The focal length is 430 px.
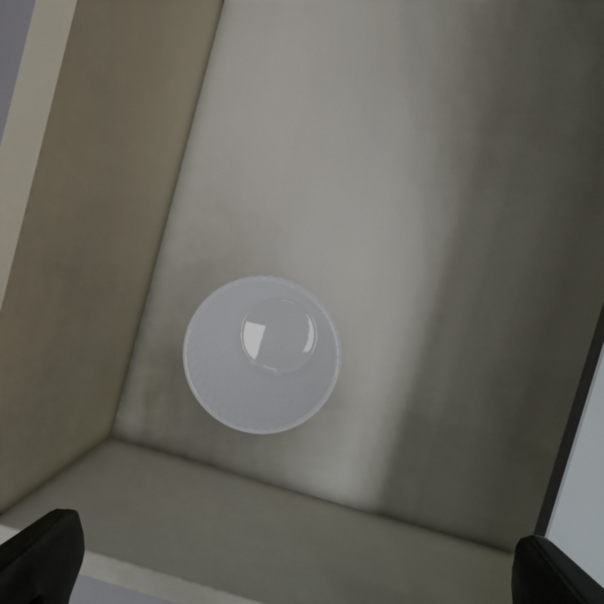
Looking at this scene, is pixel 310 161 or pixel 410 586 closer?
pixel 410 586

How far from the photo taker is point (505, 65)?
0.974 feet

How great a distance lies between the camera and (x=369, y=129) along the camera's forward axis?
0.991 ft

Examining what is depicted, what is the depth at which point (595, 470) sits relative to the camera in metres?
0.144

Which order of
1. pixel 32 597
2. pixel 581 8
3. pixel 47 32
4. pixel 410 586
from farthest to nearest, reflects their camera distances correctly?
pixel 581 8 → pixel 410 586 → pixel 47 32 → pixel 32 597

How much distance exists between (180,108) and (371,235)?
0.507 feet

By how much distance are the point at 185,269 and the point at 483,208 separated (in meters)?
0.217

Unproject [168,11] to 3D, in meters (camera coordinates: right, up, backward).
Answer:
(-0.073, 0.160, -0.234)

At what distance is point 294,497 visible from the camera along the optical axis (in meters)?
0.301

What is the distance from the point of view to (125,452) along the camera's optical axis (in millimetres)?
300

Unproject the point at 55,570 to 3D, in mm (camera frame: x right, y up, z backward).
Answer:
(-48, -52, -82)

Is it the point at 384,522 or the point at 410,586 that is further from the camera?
the point at 384,522

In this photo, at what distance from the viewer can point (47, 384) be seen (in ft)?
0.711

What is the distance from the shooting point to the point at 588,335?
300 millimetres

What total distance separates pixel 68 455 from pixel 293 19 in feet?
1.073

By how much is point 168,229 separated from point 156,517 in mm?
188

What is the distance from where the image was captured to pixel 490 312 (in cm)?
30.2

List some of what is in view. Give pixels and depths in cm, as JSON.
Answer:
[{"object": "clear cup", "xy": [233, 354], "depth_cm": 27.9}]
